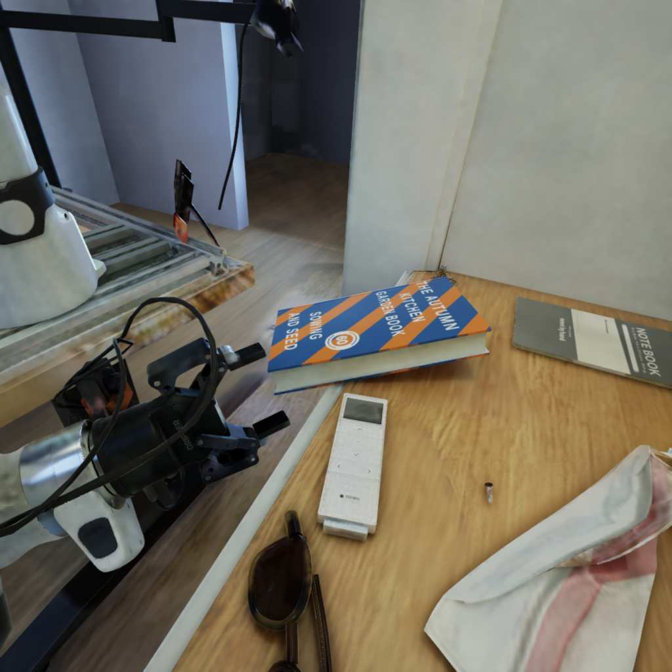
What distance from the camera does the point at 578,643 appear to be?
23.2 cm

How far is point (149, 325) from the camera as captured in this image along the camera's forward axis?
52.4 cm

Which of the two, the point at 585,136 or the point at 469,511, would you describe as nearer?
the point at 469,511

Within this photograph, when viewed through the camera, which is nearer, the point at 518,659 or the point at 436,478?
the point at 518,659

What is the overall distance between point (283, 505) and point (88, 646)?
0.852 metres

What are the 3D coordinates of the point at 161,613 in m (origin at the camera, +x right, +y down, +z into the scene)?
(-0.382, 0.606, 0.861)

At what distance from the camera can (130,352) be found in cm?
51.5

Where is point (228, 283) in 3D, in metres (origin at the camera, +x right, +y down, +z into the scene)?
(-0.171, -0.083, 0.623)

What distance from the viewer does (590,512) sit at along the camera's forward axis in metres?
0.283

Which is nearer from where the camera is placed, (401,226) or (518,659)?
(518,659)

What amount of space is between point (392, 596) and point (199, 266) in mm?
479

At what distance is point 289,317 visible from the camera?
511 millimetres

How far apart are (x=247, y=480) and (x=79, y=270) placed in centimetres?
83.2

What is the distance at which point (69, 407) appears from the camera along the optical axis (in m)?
0.412

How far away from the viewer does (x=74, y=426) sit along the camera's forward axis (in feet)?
1.126

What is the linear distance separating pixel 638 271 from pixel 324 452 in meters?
0.511

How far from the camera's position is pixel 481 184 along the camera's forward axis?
1.851 ft
